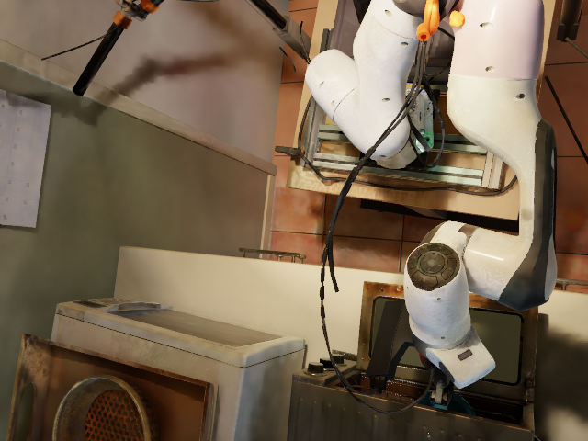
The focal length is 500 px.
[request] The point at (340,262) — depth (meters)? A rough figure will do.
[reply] 2.2 m
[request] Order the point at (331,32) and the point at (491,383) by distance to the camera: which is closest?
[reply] the point at (491,383)
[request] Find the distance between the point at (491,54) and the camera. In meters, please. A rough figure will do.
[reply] 0.6 m
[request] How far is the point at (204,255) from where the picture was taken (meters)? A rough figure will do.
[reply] 1.4 m
